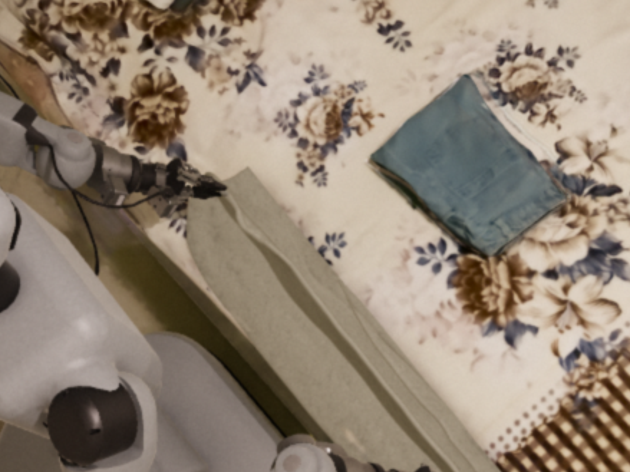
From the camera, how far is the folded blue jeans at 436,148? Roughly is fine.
Looks like 2.0 m.
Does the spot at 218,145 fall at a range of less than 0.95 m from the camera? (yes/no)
no
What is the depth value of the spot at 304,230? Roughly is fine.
Roughly 2.0 m from the viewpoint.
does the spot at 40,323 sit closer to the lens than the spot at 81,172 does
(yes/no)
yes
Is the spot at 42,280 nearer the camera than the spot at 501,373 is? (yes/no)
yes
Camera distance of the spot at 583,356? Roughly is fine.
The depth is 1.8 m.
